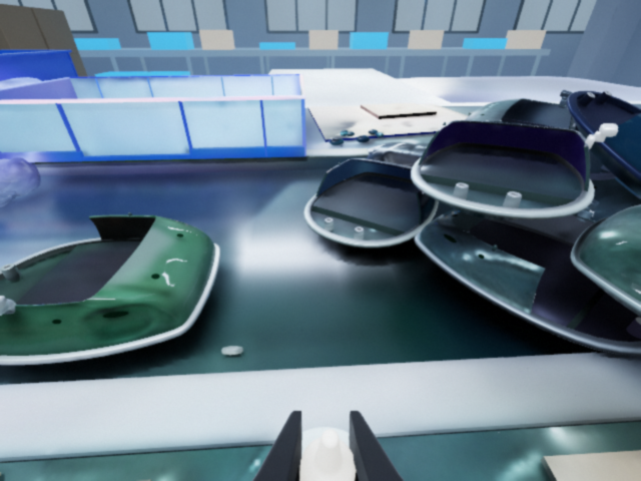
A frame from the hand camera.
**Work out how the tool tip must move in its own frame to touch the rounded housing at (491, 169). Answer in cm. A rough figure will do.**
You'd move 16 centimeters to the right, 7 centimeters up and 21 centimeters forward.

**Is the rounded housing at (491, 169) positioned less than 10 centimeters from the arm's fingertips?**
nope

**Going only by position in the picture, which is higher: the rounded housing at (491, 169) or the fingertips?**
In the picture, the rounded housing at (491, 169) appears higher than the fingertips.

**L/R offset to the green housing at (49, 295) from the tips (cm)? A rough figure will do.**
That's 21 centimeters to the left.

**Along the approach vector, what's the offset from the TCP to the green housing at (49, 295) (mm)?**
133 millimeters from the fingertips.

